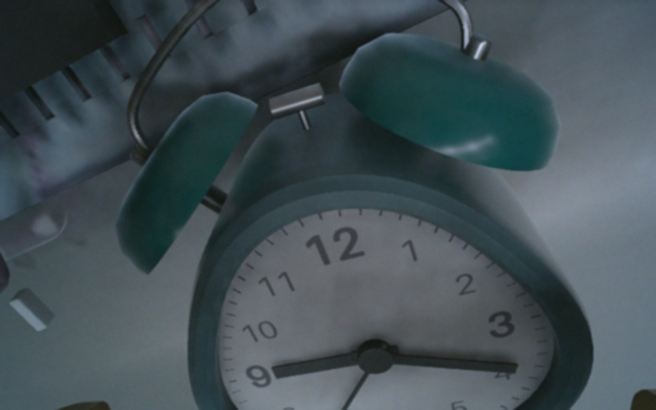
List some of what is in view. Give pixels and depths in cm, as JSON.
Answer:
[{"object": "teal alarm clock", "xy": [445, 292], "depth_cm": 9.3}]

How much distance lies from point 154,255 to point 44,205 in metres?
0.13

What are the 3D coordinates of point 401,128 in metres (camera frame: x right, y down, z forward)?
(0.011, -0.012, 0.076)

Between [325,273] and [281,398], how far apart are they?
3.7cm

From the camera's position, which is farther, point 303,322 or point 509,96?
point 303,322

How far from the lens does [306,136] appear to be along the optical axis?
91 mm

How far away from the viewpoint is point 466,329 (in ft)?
0.32

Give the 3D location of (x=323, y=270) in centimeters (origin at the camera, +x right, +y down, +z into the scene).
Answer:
(-0.1, 1.2, 9.1)

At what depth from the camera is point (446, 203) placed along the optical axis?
78mm

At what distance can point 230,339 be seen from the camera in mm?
101

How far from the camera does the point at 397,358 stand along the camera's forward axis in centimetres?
9.9

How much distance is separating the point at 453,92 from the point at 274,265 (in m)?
0.04

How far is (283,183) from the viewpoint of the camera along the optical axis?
7.9 centimetres

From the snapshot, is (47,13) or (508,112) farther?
(47,13)

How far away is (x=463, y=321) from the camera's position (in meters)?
0.10

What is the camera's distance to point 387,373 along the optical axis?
0.10 meters

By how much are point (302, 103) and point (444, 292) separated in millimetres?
45
